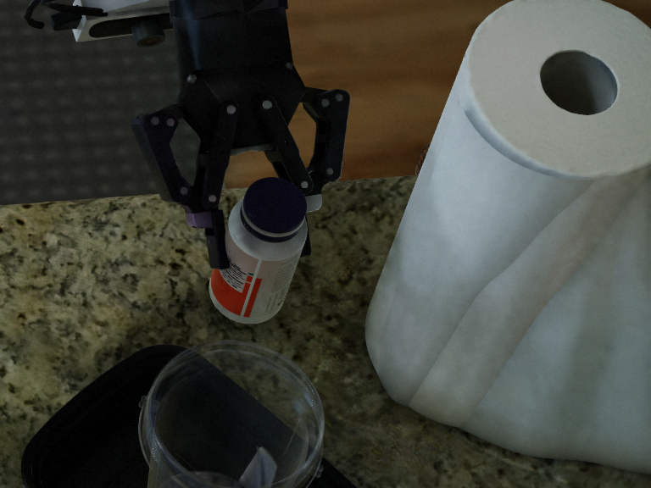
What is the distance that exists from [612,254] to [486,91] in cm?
13.2

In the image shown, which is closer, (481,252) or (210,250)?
(481,252)

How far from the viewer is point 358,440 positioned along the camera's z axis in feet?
5.457

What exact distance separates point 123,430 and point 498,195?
0.308 meters

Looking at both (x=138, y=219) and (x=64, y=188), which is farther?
(x=64, y=188)

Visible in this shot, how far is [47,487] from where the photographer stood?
1.589 meters

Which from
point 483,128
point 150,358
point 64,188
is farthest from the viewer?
point 64,188

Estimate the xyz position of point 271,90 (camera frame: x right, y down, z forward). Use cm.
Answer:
(-3.4, -9.7, 164.1)

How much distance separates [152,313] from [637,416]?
0.320 m

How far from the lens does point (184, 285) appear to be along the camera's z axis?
170.7 cm

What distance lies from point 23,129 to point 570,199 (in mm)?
1561

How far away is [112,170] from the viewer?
115.97 inches

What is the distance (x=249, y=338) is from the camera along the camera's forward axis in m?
1.692

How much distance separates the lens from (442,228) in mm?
1542

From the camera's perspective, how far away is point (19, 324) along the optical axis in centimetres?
166.7

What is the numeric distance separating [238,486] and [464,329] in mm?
168

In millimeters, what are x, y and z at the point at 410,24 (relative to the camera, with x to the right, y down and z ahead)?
(103, -265, 3148)

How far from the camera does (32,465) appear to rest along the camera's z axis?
5.138ft

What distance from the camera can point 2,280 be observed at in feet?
5.523

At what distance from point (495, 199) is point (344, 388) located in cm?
24.4

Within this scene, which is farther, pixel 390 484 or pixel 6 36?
pixel 6 36

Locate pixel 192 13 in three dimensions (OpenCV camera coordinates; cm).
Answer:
(-8.2, -14.3, 161.1)

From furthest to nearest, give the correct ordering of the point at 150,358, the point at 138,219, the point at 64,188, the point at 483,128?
1. the point at 64,188
2. the point at 138,219
3. the point at 150,358
4. the point at 483,128
